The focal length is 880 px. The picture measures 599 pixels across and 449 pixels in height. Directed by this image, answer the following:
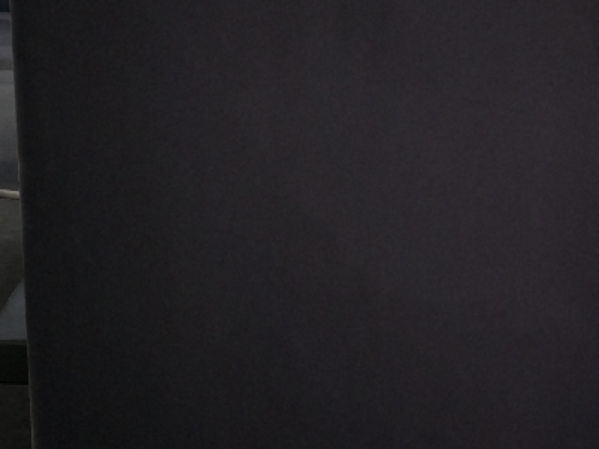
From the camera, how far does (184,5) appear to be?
24.5 centimetres

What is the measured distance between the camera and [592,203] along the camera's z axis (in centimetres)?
19.0

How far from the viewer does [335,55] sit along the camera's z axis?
22.0cm

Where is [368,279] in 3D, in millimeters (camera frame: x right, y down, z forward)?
(17, 14, 226)

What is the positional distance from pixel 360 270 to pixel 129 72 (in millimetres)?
94

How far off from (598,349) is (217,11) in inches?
5.02

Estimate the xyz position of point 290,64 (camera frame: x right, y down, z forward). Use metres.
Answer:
(-0.003, -0.040, 0.228)

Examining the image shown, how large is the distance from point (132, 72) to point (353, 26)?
0.077m

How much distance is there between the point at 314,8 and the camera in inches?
8.69

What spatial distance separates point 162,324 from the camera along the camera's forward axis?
275mm

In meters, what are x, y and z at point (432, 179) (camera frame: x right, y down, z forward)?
(0.030, -0.010, 0.210)

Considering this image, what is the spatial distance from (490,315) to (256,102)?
82mm

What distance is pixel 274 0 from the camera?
227 millimetres

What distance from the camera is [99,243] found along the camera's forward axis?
285 millimetres

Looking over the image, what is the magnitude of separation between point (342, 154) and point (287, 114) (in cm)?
1.9

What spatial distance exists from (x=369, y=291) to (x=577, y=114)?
0.066 m

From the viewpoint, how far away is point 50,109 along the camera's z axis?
287 millimetres

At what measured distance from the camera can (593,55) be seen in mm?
185
